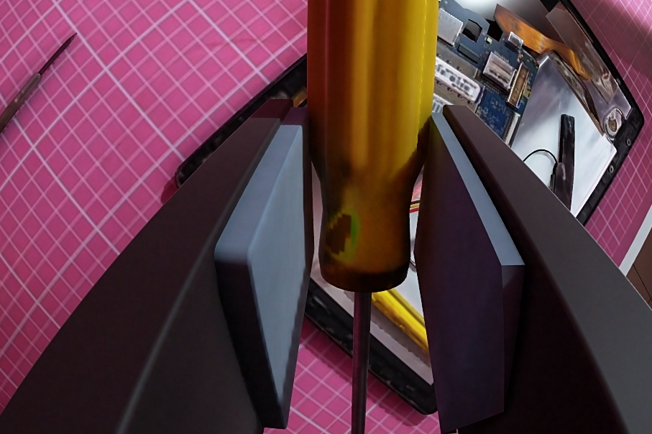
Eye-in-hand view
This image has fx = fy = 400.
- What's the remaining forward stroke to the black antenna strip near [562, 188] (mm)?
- 112 mm
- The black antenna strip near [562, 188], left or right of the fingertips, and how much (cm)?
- right: 10.7 cm
